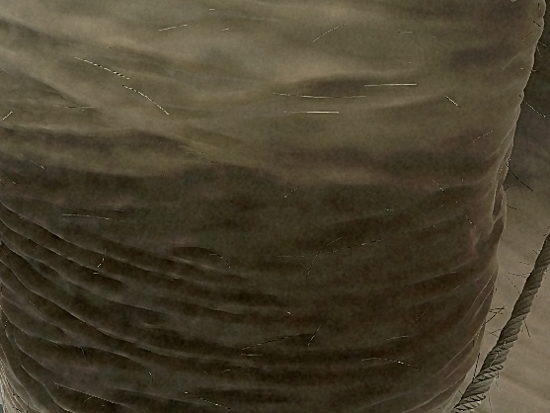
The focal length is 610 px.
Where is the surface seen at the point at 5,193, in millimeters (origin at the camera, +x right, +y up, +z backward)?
(-26, 1, -58)

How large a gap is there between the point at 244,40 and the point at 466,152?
2.6 cm

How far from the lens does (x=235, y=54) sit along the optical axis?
0.150ft

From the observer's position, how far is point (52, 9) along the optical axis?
4.7 centimetres

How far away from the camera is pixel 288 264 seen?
0.055 m

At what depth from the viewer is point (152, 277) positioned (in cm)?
5.6

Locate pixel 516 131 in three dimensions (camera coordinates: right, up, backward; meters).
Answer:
(0.047, 0.015, -0.120)

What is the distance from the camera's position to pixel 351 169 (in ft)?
0.168

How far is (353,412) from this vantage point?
0.062 metres

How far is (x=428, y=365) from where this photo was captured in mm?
65

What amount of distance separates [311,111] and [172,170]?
0.012 metres

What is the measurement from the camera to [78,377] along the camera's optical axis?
6.1cm

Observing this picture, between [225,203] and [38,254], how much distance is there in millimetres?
21

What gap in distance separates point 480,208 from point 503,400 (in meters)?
0.102

